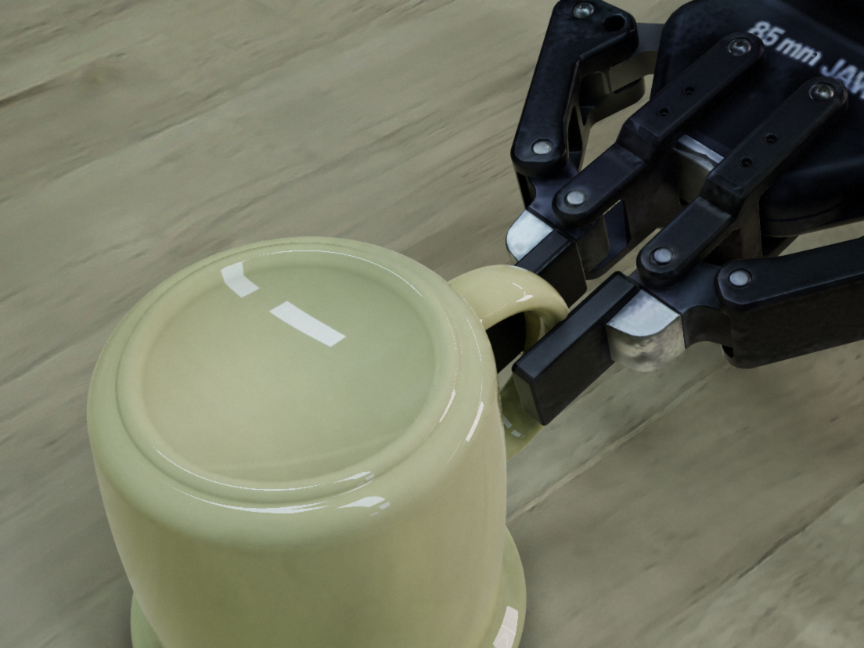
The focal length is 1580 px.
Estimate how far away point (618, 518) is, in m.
0.415
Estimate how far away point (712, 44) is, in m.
0.403
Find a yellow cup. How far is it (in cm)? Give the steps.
Pixel: (313, 621)
Edges: (95, 468), (507, 528)
Size in the image = √((507 - 95)² + (528 - 468)²) = 416 px
Actual size ≈ 8.8 cm
Depth = focal length × actual size / size in the image = 1580 × 8.8 / 416 = 33.4 cm
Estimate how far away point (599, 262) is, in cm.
40.0
